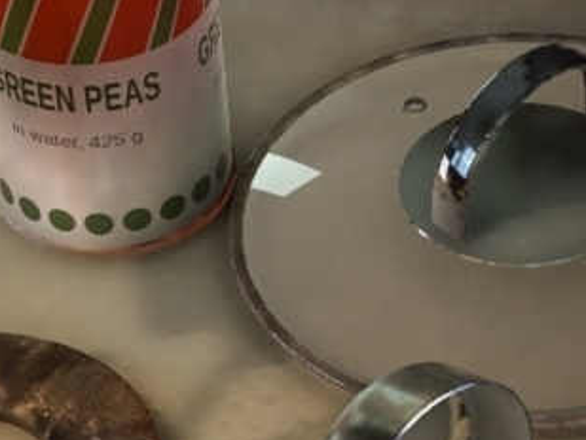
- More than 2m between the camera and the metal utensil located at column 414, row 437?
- no
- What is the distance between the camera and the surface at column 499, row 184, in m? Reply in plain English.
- Around 0.856m.
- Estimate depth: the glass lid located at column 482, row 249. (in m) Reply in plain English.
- That's 0.839m.
